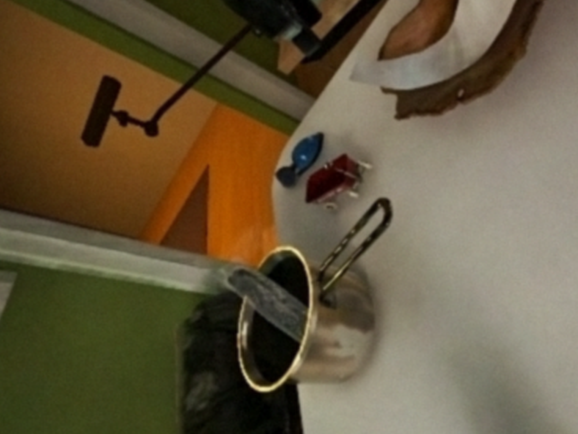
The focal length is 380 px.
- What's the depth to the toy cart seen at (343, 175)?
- Around 551 millimeters.
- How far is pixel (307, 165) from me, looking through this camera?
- Around 688 millimeters.
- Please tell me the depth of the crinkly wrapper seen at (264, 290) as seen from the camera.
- Around 485 millimeters.
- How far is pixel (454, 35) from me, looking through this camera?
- Around 437 millimeters.
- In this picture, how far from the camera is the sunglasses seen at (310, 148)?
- Around 680 millimeters.
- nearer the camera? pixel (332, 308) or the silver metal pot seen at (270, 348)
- Pixel (332, 308).
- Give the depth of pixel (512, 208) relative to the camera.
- Around 330 millimeters.
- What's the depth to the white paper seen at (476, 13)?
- Around 390 millimeters.
